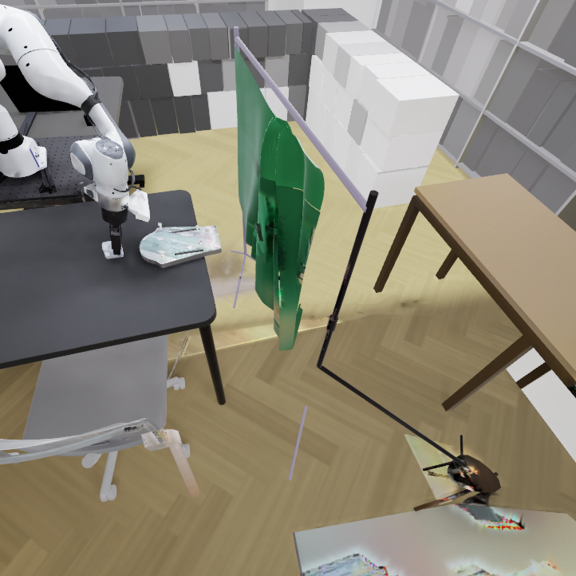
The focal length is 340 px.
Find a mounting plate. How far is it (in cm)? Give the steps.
Pixel: (195, 243)
Opposite edges: (139, 251), (216, 230)
Size in pixels = sqrt((216 - 139)**2 + (251 - 230)**2) = 80 px
True size ~ 27.9 cm
Depth = focal length * true size / size in pixels = 340 * 27.9 / 80 = 118.6 cm
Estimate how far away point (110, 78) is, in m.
2.048
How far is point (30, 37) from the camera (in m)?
0.863
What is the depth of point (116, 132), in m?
1.012
